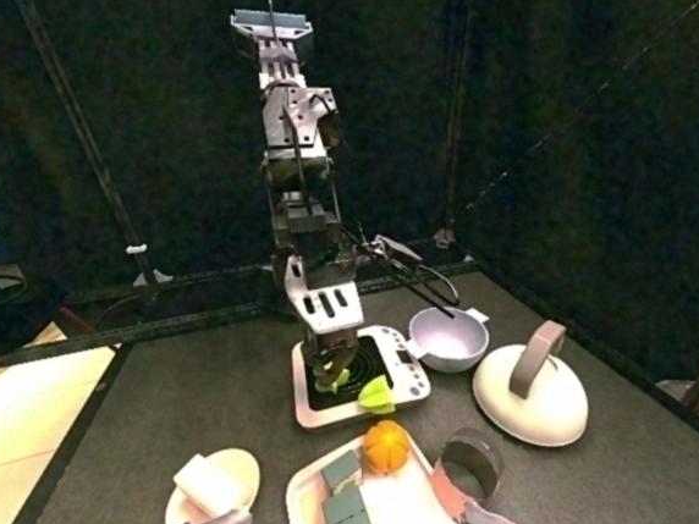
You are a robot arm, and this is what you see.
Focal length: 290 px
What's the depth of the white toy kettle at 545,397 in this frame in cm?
30.1 cm
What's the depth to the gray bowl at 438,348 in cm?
46.1 cm
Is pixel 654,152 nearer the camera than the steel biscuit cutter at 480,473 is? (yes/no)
no
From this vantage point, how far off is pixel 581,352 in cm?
42.6 cm
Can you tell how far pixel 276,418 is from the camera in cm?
38.5 cm
